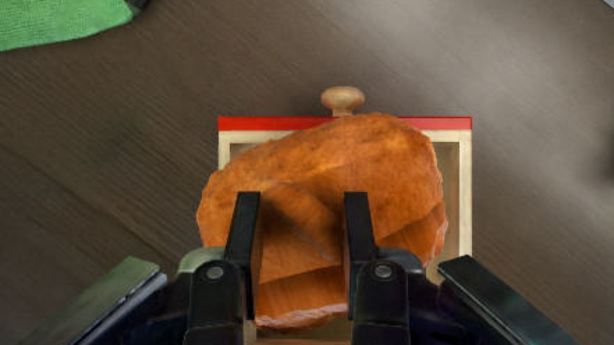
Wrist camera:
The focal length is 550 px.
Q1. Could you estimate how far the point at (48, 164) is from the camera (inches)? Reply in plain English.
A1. The range from the camera to the point at (48, 164) is 13.6 in.

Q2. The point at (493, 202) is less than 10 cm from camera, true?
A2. no

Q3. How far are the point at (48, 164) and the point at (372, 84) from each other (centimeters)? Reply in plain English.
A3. Measured point to point, the point at (48, 164) and the point at (372, 84) are 20.8 cm apart.

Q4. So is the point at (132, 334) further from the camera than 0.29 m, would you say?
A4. no

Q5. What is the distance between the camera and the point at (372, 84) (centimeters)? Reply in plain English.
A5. Looking through the camera, the point at (372, 84) is about 33.1 cm away.

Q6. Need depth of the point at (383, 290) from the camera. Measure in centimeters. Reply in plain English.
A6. In this image, the depth of the point at (383, 290) is roughly 12.7 cm.

